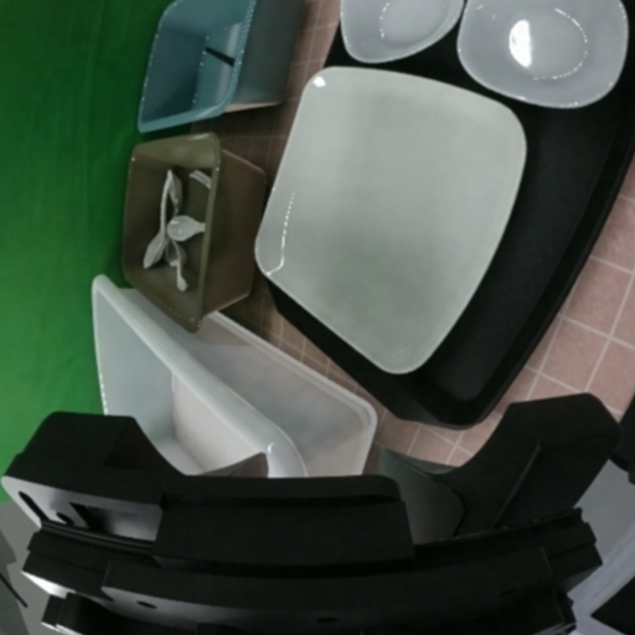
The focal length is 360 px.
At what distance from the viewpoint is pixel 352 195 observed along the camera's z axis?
12.64 inches

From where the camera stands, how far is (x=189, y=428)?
657 millimetres

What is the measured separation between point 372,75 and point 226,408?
306mm

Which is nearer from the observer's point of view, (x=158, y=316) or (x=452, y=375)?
(x=452, y=375)

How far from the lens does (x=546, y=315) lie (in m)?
0.212

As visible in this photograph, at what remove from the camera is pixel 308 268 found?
1.218 ft

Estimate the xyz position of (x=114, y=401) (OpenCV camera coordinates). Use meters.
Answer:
(-0.384, 0.156, 0.602)

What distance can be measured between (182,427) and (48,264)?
15.93 inches

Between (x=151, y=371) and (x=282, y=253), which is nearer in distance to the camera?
(x=282, y=253)

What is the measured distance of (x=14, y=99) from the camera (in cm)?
33.4

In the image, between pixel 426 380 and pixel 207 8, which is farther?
pixel 207 8

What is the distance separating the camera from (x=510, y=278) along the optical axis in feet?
0.796

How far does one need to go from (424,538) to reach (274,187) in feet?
1.171

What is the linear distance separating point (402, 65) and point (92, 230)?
0.527 meters

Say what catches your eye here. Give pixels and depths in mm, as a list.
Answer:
- white spoon (154, 247): 582 mm
- white dish (406, 4): 248 mm
- blue bin (181, 70): 483 mm
- brown bin (226, 235): 390 mm
- white square plate (378, 254): 311 mm

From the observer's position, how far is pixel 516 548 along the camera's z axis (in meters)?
0.035

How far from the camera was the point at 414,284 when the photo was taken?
291mm

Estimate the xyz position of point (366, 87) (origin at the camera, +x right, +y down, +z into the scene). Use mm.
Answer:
(44, -211, 286)
